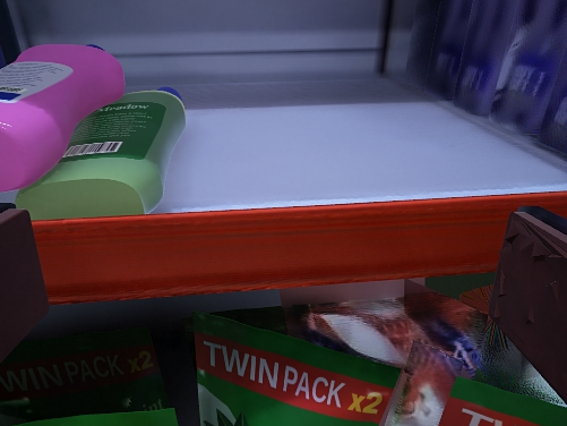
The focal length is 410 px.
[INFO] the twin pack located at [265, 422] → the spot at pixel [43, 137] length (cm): 26.5
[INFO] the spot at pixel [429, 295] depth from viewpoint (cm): 36.6
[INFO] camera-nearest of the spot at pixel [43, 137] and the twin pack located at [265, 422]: spot at pixel [43, 137]
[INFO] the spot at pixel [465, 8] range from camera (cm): 49.0
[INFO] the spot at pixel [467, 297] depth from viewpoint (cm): 48.3
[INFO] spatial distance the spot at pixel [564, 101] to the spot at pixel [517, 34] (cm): 9.1
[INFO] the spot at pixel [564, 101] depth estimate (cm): 35.3
